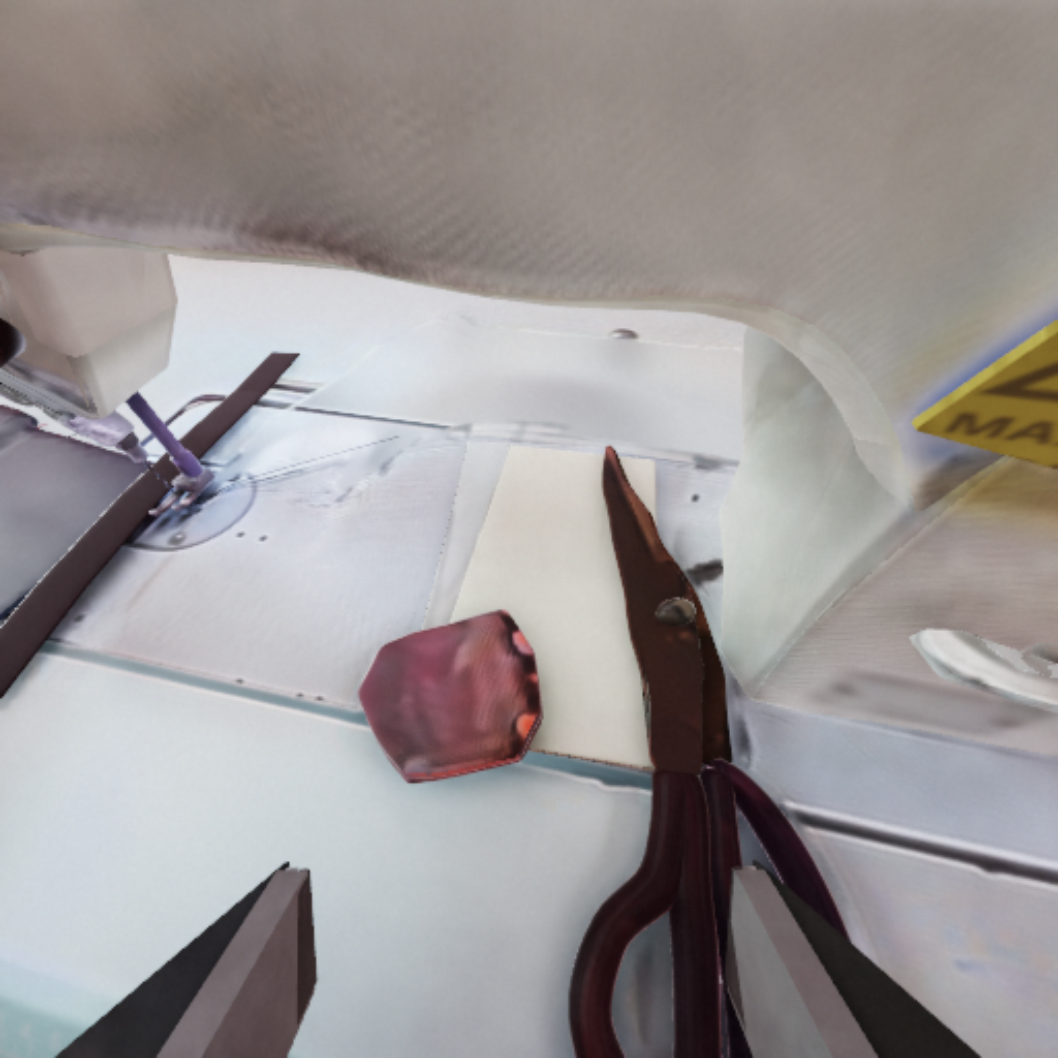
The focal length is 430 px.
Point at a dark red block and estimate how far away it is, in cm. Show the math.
Position in the image: (432, 678)
Edges: (368, 723), (539, 677)
Span in the image = sqrt((539 - 368)^2 + (723 - 677)^2) = 177 px
True span ≈ 6.3 cm
Distance from the camera = focal length * true span / span in the image = 430 * 6.3 / 177 = 15.3 cm
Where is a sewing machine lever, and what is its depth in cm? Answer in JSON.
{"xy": [970, 668], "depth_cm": 9.4}
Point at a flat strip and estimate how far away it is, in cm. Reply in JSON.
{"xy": [27, 641], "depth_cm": 18.6}
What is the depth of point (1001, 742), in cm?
15.7
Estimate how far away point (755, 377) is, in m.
0.141
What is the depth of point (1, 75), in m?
0.074
